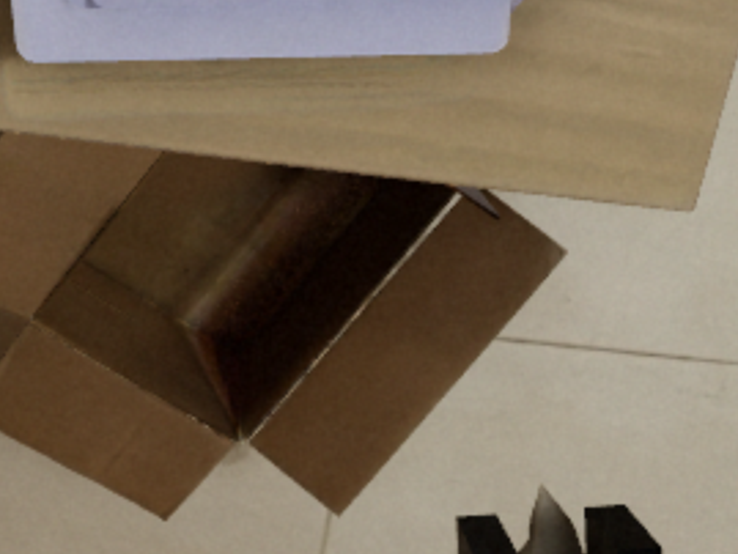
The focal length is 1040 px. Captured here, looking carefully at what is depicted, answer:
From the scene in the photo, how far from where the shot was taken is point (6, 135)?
0.766 meters

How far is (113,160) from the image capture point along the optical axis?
797 mm

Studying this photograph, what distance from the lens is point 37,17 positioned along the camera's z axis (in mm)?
171

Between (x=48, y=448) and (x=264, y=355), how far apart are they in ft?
0.703

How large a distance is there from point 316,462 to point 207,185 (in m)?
0.279

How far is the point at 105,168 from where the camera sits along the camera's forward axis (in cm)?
79.8

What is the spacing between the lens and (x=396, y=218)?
921 mm

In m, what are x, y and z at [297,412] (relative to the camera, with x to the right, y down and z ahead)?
(-0.062, 0.116, 0.900)

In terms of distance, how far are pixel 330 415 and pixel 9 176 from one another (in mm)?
332

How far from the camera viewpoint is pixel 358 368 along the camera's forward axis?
0.889 m

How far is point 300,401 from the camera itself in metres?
0.897

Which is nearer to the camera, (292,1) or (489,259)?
(292,1)

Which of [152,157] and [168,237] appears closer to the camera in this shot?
[152,157]

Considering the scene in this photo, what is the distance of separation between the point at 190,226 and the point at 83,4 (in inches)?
32.87

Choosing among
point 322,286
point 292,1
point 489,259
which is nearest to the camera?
point 292,1

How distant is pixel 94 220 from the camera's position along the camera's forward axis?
81.6cm

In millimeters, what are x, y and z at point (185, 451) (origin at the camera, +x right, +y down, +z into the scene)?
(-160, 151, 912)
